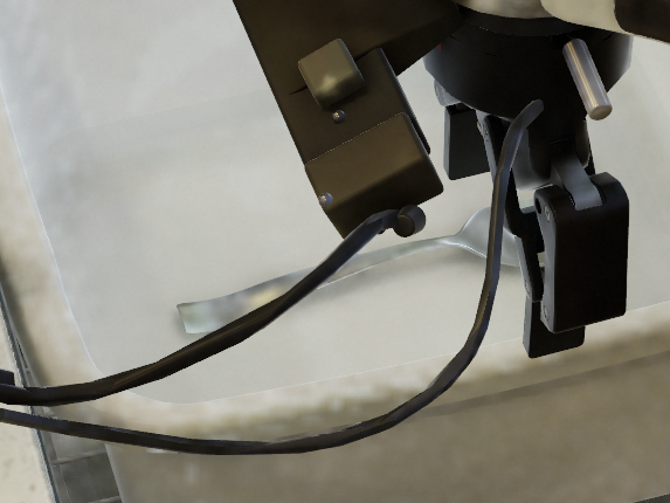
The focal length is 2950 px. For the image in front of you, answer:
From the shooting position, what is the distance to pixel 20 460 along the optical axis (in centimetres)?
105.0

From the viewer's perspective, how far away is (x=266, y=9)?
0.968m

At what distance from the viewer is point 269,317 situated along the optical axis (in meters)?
0.876

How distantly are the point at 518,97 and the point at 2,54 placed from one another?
0.392 metres

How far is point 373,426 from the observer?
0.891 m

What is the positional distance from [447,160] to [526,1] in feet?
0.620

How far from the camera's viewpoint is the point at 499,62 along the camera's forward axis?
981 mm

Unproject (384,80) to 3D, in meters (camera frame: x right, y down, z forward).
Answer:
(0.016, -0.054, 0.936)

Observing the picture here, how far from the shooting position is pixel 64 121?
1.384m

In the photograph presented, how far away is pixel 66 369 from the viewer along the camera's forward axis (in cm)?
112.2

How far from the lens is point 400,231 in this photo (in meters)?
0.914

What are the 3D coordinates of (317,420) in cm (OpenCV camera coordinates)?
(-0.7, 6.4, 112.0)

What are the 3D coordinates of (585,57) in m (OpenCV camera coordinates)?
(0.081, -0.063, 0.960)

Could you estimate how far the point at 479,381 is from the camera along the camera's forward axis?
1.128 metres
